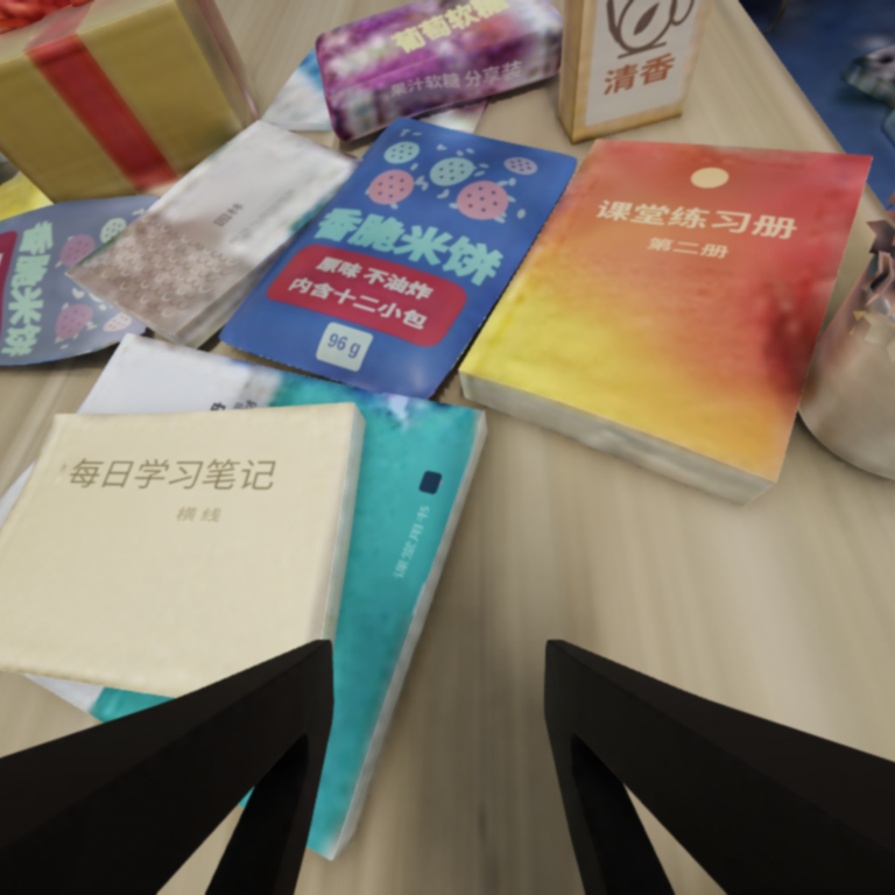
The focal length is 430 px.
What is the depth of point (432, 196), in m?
0.30
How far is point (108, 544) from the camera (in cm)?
21.4
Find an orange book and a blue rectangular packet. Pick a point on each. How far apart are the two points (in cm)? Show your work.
Orange book: pixel (619, 350), depth ≈ 21.8 cm
Blue rectangular packet: pixel (402, 328), depth ≈ 25.2 cm
Difference across the image ≈ 11.5 cm
Depth difference = 25.2 - 21.8 = 3.4 cm
Straight-line distance = √(difference across the image² + depth difference²) = √(11.5² + 3.4²) = 12.0 cm
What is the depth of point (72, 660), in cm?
19.0
